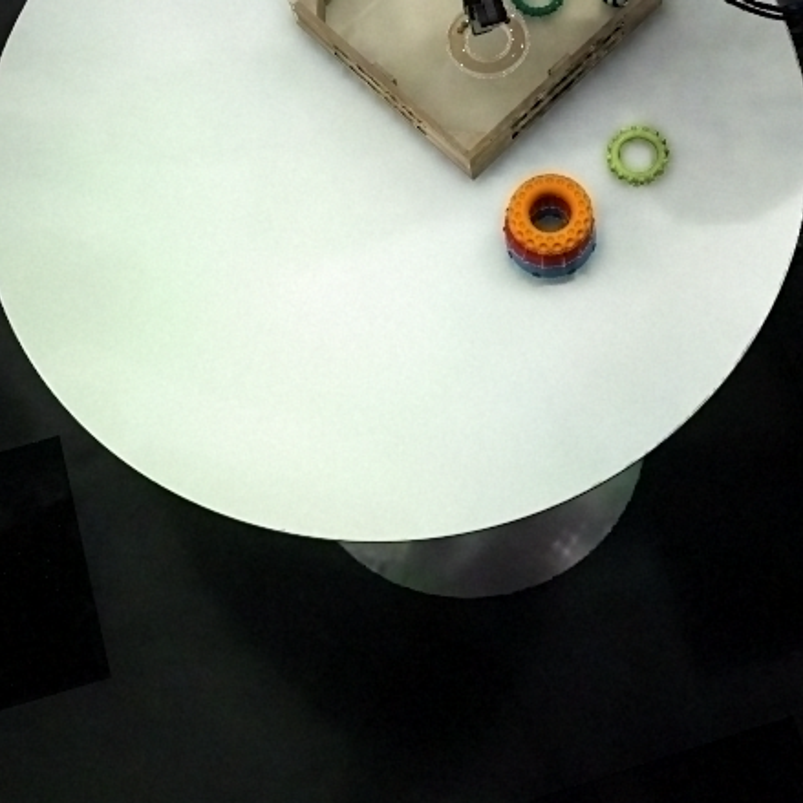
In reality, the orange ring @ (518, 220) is 0.09 meters wide.
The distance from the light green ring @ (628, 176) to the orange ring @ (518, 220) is 0.16 meters.
